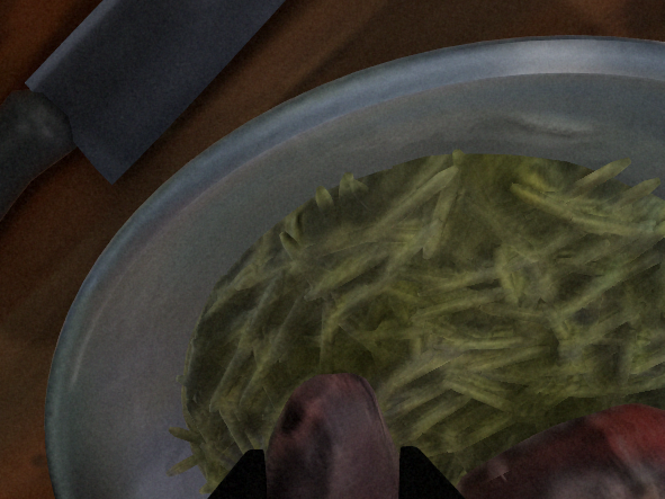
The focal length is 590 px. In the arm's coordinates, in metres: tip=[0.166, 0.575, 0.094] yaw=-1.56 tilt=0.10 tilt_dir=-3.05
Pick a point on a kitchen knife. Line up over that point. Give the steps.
Kitchen knife: pixel (187, 21)
Where the gripper would land: (330, 414)
Error right in the picture ≈ -0.026 m
Error up in the picture ≈ 0.074 m
Picture right, in the arm's axes = (cos(yaw), sin(yaw)) = (cos(-1.56), sin(-1.56)) = (0.011, -1.000)
Picture up, in the arm's axes = (-sin(yaw), cos(yaw)) = (1.000, 0.011)
Move = error right × picture right + error up × picture up = -0.026 × (0.011, -1.000) + 0.074 × (1.000, 0.011) = (0.074, 0.027) m
Goal = tip + move = (0.166, 0.575) + (0.074, 0.027) = (0.240, 0.602) m
Length of the move = √(0.074² + 0.027²) = 0.079 m
Lined up before moving (within 0.02 m)? 0.079 ≥ 0.02, so no
